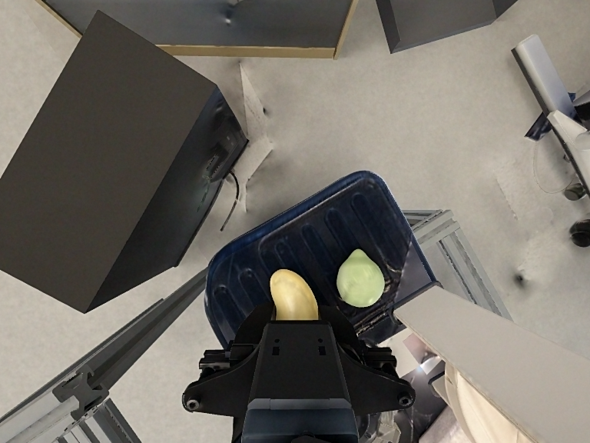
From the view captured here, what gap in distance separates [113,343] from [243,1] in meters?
0.649

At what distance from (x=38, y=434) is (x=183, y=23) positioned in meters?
0.737

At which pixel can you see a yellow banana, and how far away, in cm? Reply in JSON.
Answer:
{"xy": [295, 290], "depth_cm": 16.1}

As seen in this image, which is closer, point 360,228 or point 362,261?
point 362,261

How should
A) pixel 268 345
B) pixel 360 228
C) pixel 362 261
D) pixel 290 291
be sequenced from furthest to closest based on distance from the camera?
pixel 360 228
pixel 362 261
pixel 290 291
pixel 268 345

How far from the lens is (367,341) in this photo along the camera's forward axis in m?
0.213

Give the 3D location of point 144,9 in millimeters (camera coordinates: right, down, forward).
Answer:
(-323, -452, 540)

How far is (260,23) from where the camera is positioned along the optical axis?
1.921 feet

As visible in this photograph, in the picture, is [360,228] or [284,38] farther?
[284,38]

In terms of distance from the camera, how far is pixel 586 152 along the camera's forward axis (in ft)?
2.276

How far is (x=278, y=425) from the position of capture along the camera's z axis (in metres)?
0.064

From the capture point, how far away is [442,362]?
0.715 ft

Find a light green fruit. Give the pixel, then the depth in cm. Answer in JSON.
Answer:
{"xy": [357, 282], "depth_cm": 17.8}

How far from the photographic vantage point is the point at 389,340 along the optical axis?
214 mm

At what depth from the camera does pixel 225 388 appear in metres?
0.108

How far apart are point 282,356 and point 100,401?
0.269 m

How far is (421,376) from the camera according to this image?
217mm

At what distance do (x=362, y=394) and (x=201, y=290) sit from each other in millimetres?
543

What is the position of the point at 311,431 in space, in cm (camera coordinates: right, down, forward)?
(0.4, 5.2, 6.2)
